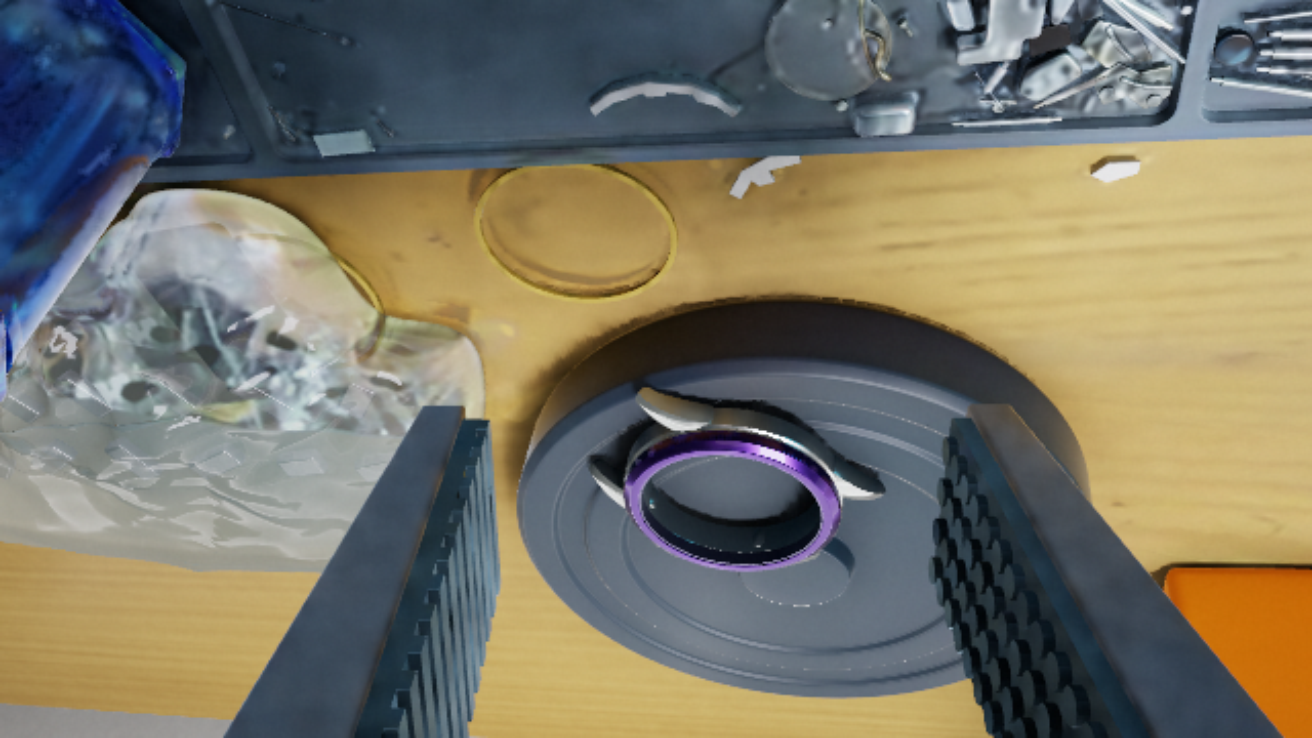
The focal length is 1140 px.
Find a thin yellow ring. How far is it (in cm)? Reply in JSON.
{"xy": [642, 185], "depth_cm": 18.4}
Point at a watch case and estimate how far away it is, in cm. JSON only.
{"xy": [702, 542], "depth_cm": 21.6}
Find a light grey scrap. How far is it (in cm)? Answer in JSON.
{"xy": [755, 171], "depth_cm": 17.9}
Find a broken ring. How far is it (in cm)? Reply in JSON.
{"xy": [732, 109], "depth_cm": 16.9}
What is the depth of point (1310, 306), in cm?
18.5
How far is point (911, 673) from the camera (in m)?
0.253
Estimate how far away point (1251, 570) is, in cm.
23.3
